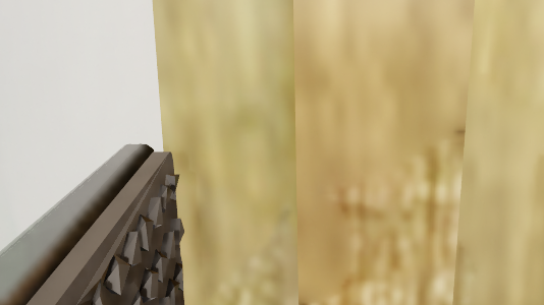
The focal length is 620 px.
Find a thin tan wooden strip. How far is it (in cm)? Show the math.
Pixel: (371, 183)
Endpoints: (295, 142), (464, 142)
Size in pixels = 464 − 295 = 169 px
Physical size ≈ 2.2 cm
Distance from the camera = focal length × physical size ÷ size in pixels = 620 × 2.2 ÷ 169 = 8.1 cm
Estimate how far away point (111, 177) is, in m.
0.062
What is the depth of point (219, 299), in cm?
9.2
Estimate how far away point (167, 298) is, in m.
0.067
